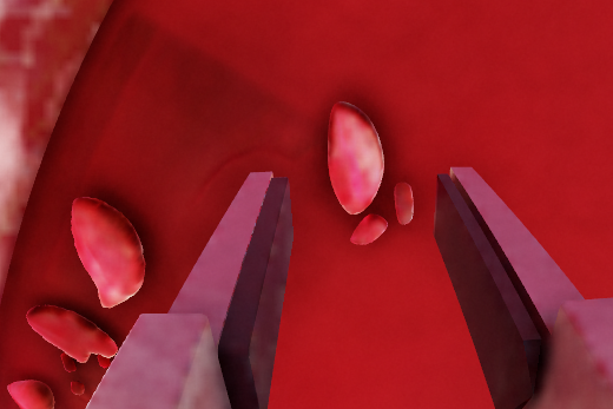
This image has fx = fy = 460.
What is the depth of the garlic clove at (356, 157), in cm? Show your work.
Actual size ≈ 1.3 cm
Opposite edges: (328, 157), (382, 157)
Size in pixels = 382 - 328 = 54 px
Distance = focal length × actual size / size in pixels = 460 × 1.3 / 54 = 11.1 cm
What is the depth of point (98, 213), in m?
0.116
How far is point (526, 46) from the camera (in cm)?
10.1
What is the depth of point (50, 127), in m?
0.111
